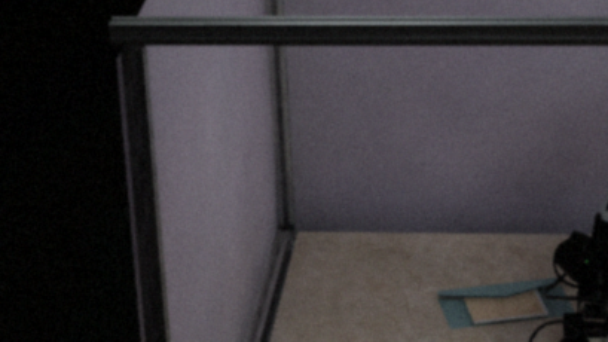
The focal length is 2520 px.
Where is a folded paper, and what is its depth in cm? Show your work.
Position in the image: (516, 311)
Opposite edges: (469, 311), (544, 302)
Span in the image = √((544 − 469)² + (311 − 302)²) = 76 px
Real span ≈ 13.0 cm
Depth = focal length × real span ÷ span in the image = 2520 × 13.0 ÷ 76 = 431.1 cm
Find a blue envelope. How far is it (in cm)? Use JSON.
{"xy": [452, 313], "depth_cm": 434.0}
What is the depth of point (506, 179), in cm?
466.9
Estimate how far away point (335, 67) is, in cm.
460.6
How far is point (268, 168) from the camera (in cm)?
459.2
